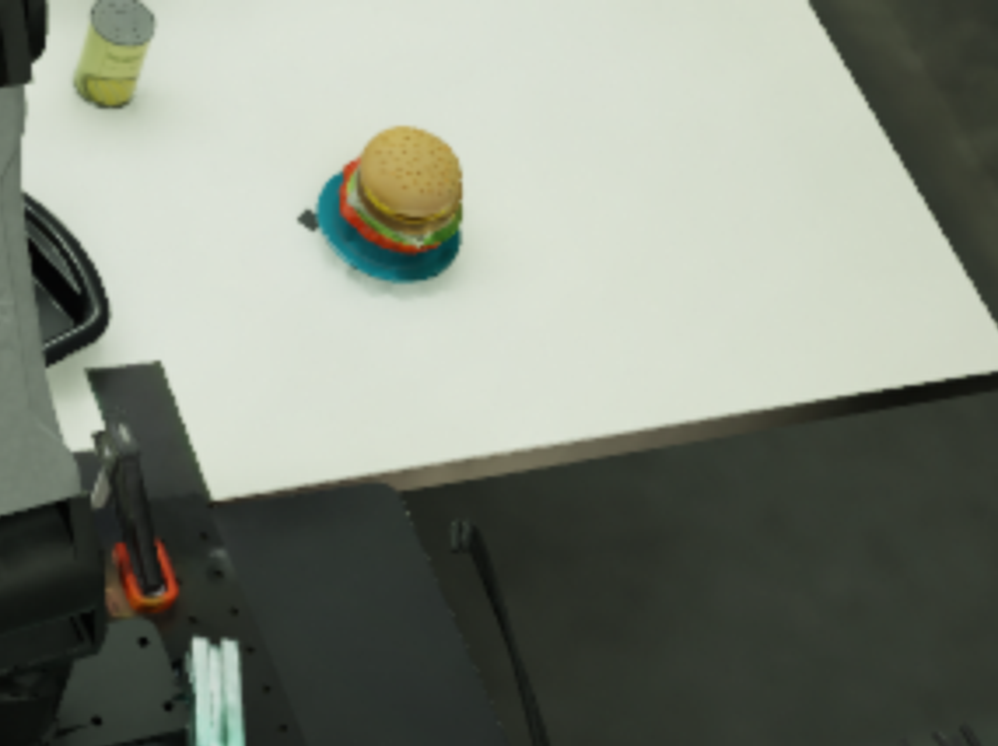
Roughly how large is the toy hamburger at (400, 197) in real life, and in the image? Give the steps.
Physical size ≈ 8.0 cm
Edges: (400, 126), (400, 251)
Size in pixels = 251 − 126 = 125 px
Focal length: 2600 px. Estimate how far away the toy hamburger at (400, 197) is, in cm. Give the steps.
Distance from the camera = focal length × physical size / size in pixels = 2600 × 8.0 / 125 = 166.4 cm
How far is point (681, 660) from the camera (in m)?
2.561
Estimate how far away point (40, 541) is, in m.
1.229
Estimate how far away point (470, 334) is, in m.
1.693
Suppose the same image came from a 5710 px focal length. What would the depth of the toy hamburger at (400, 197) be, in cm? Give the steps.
Distance from the camera = focal length × physical size / size in pixels = 5710 × 8.0 / 125 = 365.4 cm
